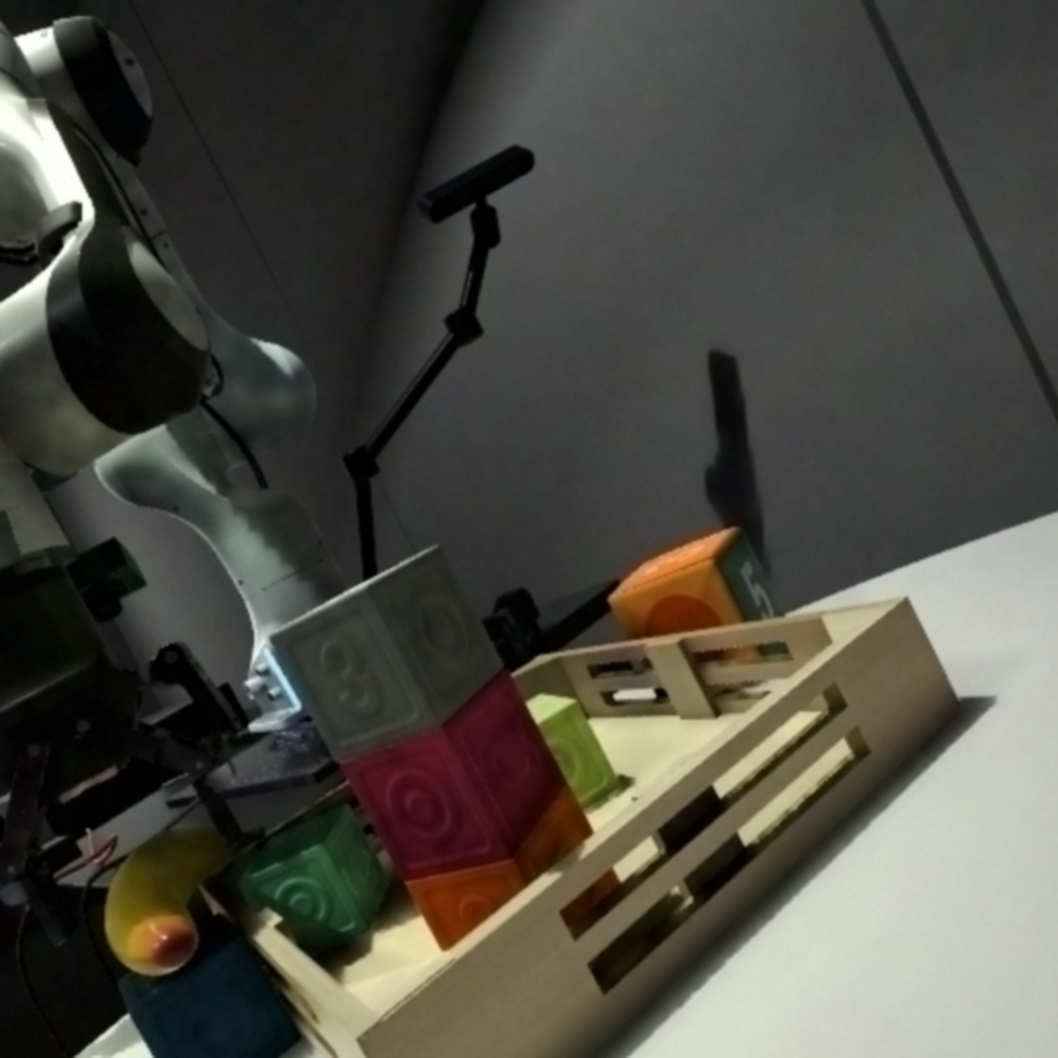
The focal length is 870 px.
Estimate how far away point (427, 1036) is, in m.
0.253
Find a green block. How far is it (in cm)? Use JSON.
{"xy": [329, 892], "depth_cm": 44.3}
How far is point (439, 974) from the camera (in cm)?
25.7
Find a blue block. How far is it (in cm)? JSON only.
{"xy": [230, 1015], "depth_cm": 36.7}
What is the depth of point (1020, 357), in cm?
107.8
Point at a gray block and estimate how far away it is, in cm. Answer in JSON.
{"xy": [411, 640], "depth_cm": 30.2}
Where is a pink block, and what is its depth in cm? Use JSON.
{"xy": [435, 790], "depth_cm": 30.6}
